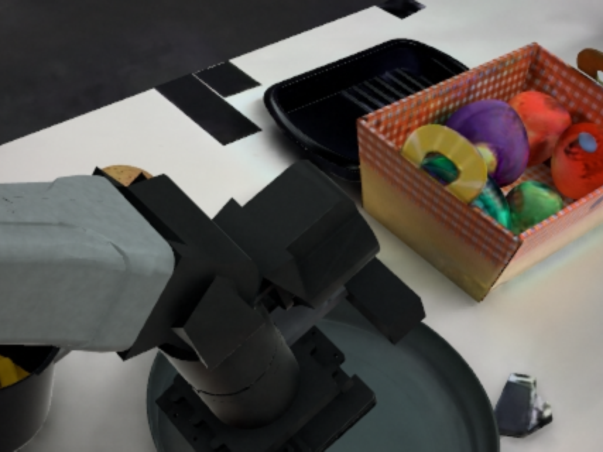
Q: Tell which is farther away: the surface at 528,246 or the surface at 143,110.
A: The surface at 143,110.
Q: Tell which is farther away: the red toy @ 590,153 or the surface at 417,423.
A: The red toy @ 590,153.
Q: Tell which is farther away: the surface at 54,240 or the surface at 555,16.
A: The surface at 555,16.
